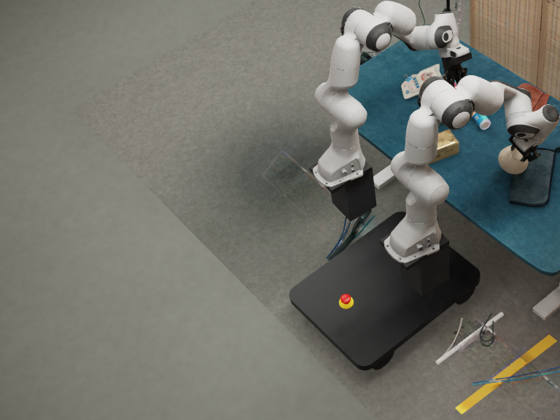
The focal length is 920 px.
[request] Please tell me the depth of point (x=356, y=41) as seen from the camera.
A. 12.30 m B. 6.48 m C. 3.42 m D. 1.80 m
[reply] C.
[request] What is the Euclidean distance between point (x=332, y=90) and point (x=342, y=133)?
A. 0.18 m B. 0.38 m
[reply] A.
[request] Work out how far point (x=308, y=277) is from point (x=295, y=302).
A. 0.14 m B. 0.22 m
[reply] A.
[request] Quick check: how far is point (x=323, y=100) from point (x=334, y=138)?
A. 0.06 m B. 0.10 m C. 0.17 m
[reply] C.
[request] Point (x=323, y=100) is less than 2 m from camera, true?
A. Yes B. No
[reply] B.
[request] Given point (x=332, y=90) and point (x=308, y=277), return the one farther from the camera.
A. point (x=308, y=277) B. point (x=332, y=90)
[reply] A.
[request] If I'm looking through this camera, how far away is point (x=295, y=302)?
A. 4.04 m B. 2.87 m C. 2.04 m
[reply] A.
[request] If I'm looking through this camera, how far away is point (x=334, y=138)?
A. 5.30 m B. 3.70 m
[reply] B.
